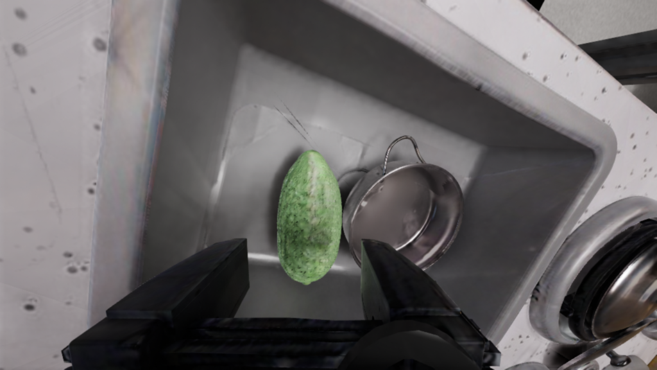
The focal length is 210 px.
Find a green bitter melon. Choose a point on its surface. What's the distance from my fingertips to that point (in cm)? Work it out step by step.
Where the fingertips would meet: pixel (304, 261), depth ≈ 9.7 cm
Green bitter melon: pixel (318, 225), depth ≈ 12.4 cm
Forward = object depth - fingertip depth = 12.4 - 9.7 = 2.7 cm
Right of the fingertips ≈ 0.5 cm
Down from the fingertips ≈ -1.1 cm
Total distance = √(forward² + right² + down²) = √(2.7² + 0.5² + (-1.1)²) = 3.0 cm
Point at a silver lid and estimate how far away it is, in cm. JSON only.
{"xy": [621, 337], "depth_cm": 16.4}
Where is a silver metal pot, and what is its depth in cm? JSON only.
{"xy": [401, 198], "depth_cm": 18.2}
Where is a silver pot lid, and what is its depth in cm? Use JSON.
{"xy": [640, 291], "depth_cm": 13.8}
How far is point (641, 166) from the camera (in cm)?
14.5
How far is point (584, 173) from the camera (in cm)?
13.3
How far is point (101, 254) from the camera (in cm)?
7.5
